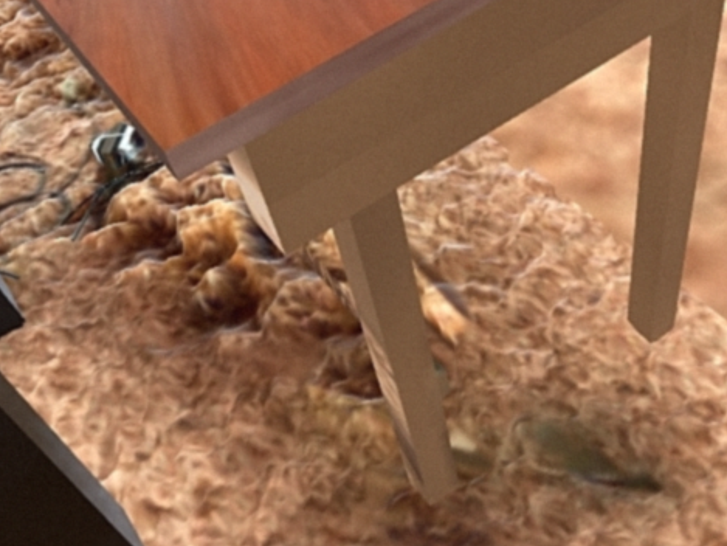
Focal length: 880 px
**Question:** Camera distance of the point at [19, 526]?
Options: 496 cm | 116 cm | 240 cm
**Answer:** 116 cm

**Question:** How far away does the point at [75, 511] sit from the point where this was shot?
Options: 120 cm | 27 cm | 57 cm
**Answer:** 120 cm

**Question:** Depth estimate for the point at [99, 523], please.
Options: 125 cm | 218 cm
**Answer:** 125 cm

